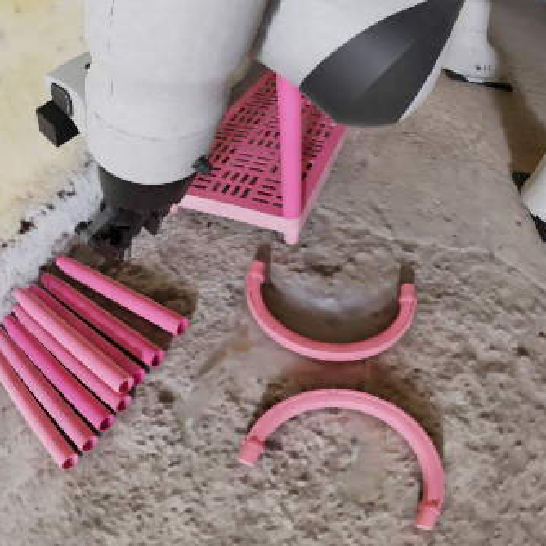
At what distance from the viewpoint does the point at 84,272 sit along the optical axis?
0.513m

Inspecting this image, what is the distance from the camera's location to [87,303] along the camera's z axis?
481 millimetres

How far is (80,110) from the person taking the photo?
0.207 m

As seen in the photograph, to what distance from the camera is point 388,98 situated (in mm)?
197

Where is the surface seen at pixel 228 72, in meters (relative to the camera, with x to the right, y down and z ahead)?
(-0.019, -0.099, 0.177)

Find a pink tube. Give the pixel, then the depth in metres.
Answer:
[103,286], 0.498 metres

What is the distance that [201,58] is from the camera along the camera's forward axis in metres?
0.156

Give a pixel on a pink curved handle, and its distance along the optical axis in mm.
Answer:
(399, 422), 382 mm

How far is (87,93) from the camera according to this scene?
190 millimetres

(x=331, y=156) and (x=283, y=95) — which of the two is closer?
(x=283, y=95)

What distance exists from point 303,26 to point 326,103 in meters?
0.049

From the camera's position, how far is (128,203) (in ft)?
0.887

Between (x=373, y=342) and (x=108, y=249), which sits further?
(x=373, y=342)

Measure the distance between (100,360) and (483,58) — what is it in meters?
1.162

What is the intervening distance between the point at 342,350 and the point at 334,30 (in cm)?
33.6

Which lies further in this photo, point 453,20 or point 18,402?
point 18,402

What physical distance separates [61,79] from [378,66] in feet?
0.646

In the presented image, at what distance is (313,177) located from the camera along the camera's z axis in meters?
0.575

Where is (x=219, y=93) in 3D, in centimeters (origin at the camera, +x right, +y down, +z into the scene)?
(-2.6, -9.9, 20.0)
